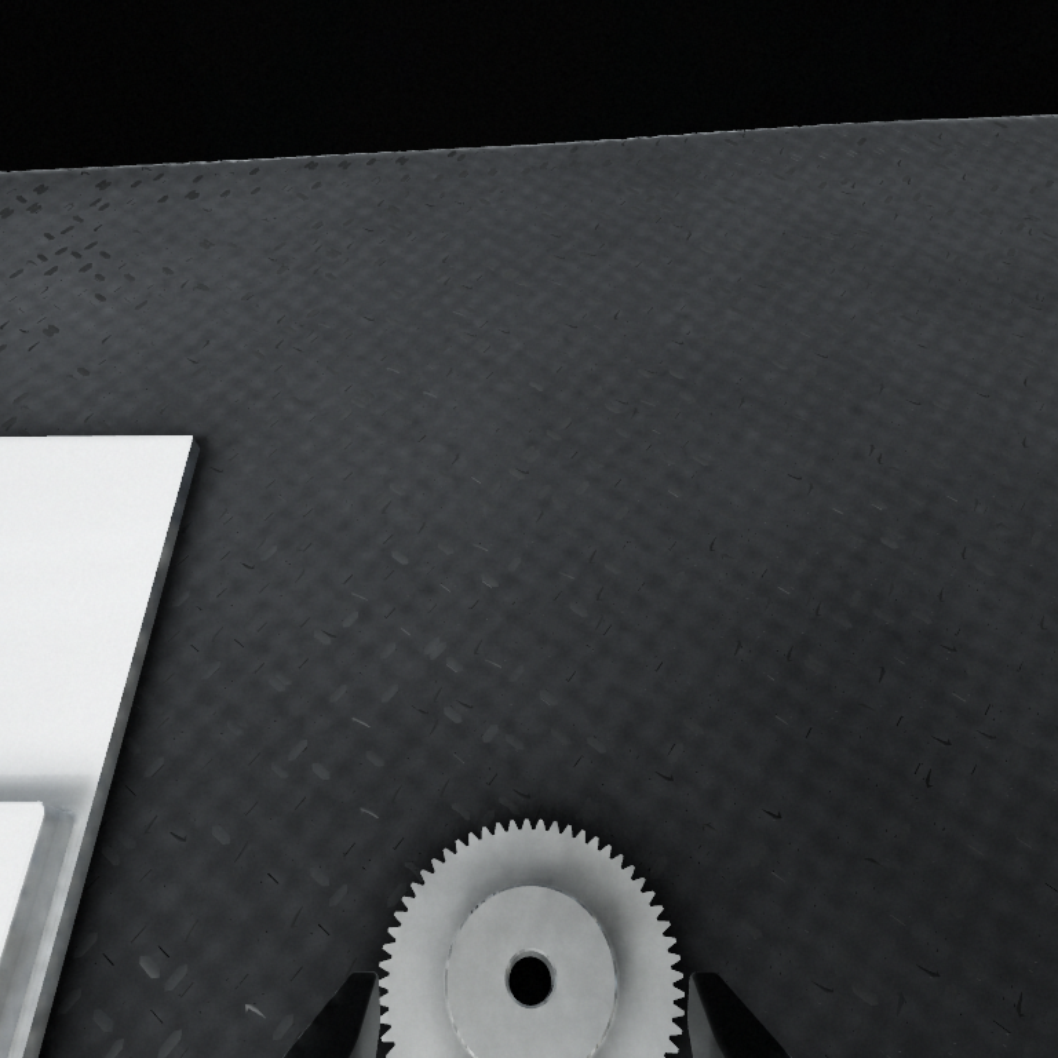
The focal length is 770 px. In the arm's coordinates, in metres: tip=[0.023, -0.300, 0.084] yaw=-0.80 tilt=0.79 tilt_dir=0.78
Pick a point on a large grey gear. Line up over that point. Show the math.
Large grey gear: pixel (433, 955)
Where the gripper would land: (530, 1000)
Error right in the image ≈ -0.020 m
Error up in the image ≈ 0.008 m
Image right, in the arm's axes = (cos(yaw), sin(yaw)) = (cos(-0.80), sin(-0.80)) = (0.697, -0.717)
Image up, in the arm's axes = (-sin(yaw), cos(yaw)) = (0.717, 0.697)
Move = error right · image right + error up · image up = -0.020 · (0.697, -0.717) + 0.008 · (0.717, 0.697) = (-0.008, 0.020) m
Goal = tip + move = (0.023, -0.300) + (-0.008, 0.020) = (0.015, -0.280) m
Length of the move = √((-0.008)² + 0.020²) = 0.022 m
Lined up to begin with (within 0.02 m)? 0.022 ≥ 0.02, so no
